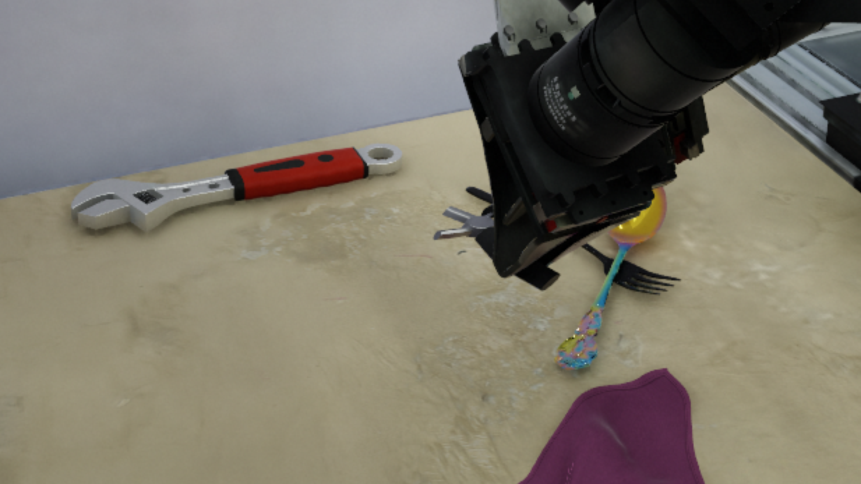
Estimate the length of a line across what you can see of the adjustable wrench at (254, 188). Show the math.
Actual span ≈ 24.8 cm
Opposite edges: (71, 213), (397, 170)
Span in pixels = √((397 - 71)² + (213 - 170)²) = 329 px
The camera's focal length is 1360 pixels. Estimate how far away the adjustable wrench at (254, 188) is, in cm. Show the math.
Depth = focal length · actual span / span in pixels = 1360 · 24.8 / 329 = 102.5 cm
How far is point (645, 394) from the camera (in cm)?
81.7
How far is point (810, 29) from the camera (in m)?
0.79
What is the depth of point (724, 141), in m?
1.10
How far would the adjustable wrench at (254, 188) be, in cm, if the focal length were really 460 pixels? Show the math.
Depth = focal length · actual span / span in pixels = 460 · 24.8 / 329 = 34.7 cm
